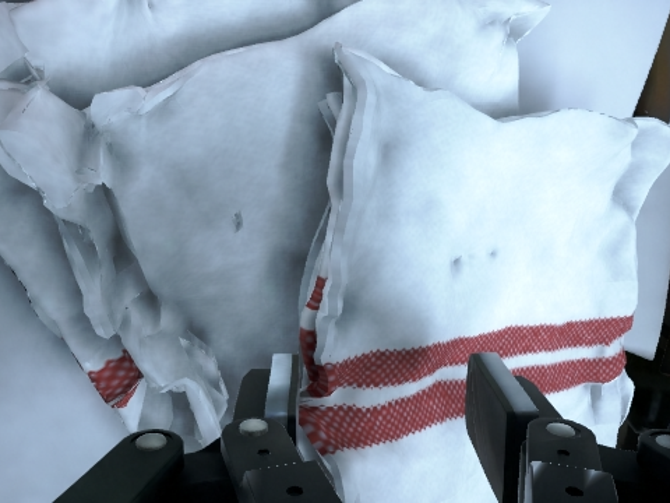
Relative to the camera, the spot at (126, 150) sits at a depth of 15 cm.
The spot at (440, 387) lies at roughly 21 cm from the camera.
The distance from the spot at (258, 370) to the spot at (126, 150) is 6 cm.
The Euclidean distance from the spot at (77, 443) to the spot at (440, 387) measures 10 cm.
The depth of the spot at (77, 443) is 18 cm.
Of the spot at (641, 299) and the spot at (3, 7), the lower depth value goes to the spot at (3, 7).
